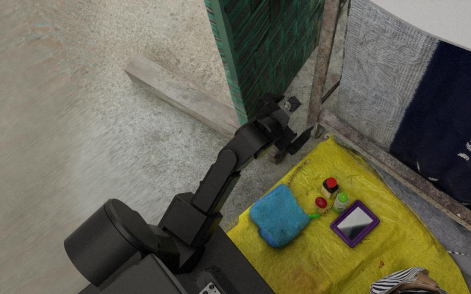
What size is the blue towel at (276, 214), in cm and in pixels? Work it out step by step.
Physical size ≈ 14.5 cm
Edges: (263, 196), (293, 238)
Size in the image = √((293 - 263)² + (238 - 196)²) = 52 px
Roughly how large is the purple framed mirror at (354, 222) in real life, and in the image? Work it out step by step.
Physical size ≈ 11.8 cm
Edges: (340, 237), (368, 209)
Size in the image = √((368 - 340)² + (237 - 209)²) = 40 px
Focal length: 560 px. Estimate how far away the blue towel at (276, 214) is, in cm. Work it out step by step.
Distance = focal length × physical size / size in the image = 560 × 14.5 / 52 = 156.2 cm
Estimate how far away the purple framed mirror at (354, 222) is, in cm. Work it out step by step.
Distance = focal length × physical size / size in the image = 560 × 11.8 / 40 = 165.2 cm
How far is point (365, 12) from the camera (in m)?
0.972
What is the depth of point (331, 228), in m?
1.594
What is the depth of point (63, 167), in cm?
173.5
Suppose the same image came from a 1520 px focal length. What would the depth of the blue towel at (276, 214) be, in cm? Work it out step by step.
Distance = focal length × physical size / size in the image = 1520 × 14.5 / 52 = 423.8 cm
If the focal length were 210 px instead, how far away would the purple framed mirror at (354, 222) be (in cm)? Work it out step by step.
Distance = focal length × physical size / size in the image = 210 × 11.8 / 40 = 62.0 cm
